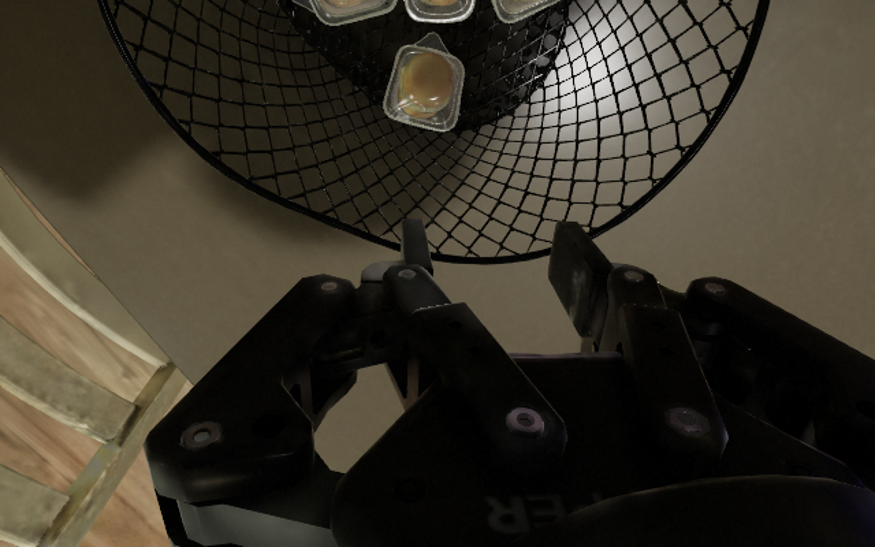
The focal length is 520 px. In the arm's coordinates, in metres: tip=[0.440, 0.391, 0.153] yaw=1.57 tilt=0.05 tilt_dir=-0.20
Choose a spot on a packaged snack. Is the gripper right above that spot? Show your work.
Packaged snack: at (420, 69)
Going straight down, the gripper lands at: (458, 163)
Error right in the image ≈ -0.020 m
Error up in the image ≈ 0.041 m
Image right, in the arm's axes = (cos(yaw), sin(yaw)) = (cos(1.57), sin(1.57)) = (0.001, 1.000)
Image up, in the arm's axes = (-sin(yaw), cos(yaw)) = (-1.000, 0.001)
Move = error right · image right + error up · image up = -0.020 · (0.001, 1.000) + 0.041 · (-1.000, 0.001) = (-0.041, -0.020) m
New position = tip + move = (0.440, 0.391) + (-0.041, -0.020) = (0.399, 0.371) m
Length of the move = √((-0.041)² + (-0.020)²) = 0.046 m
Lined up (within 0.02 m)? 0.046 ≥ 0.02, so no
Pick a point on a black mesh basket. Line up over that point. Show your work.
Black mesh basket: at (264, 193)
Going straight down, the gripper lands at: (458, 163)
Error right in the image ≈ -0.077 m
Error up in the image ≈ 0.009 m (as if seen from straight overhead; perspective puts the point's pixel below the landing spot)
Image right, in the arm's axes = (cos(yaw), sin(yaw)) = (cos(1.57), sin(1.57)) = (0.001, 1.000)
Image up, in the arm's axes = (-sin(yaw), cos(yaw)) = (-1.000, 0.001)
Move = error right · image right + error up · image up = -0.077 · (0.001, 1.000) + 0.009 · (-1.000, 0.001) = (-0.009, -0.077) m
New position = tip + move = (0.440, 0.391) + (-0.009, -0.077) = (0.431, 0.314) m
Length of the move = √((-0.009)² + (-0.077)²) = 0.078 m
Lined up to begin with (within 0.02 m)? 0.078 ≥ 0.02, so no
